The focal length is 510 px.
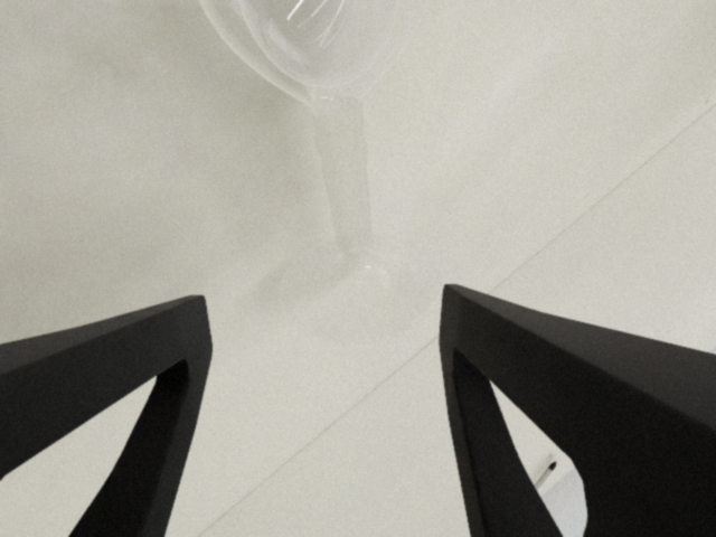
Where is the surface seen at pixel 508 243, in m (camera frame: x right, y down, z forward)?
(0.090, -0.015, 0.304)

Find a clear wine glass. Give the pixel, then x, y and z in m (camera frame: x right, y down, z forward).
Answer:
(378, 301), at (0.008, 0.013, 0.196)

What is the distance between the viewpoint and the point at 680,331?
52.3cm

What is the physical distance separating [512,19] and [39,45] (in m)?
0.181

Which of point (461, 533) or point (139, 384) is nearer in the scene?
point (139, 384)

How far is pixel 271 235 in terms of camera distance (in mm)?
220

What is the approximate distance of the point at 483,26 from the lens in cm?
21.5

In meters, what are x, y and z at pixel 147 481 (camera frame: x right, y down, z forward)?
(-0.034, 0.034, 0.081)

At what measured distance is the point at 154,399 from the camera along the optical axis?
90 mm

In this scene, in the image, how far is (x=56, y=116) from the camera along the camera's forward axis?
0.521ft

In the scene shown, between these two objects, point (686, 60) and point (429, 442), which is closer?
point (686, 60)

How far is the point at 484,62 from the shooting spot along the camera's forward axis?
0.737 ft

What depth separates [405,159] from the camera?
9.17 inches

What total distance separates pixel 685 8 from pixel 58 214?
0.314 metres

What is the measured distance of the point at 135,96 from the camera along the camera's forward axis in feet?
0.546

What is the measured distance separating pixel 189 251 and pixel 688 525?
197mm

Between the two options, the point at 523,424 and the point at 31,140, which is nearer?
the point at 31,140

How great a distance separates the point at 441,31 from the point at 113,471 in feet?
0.637
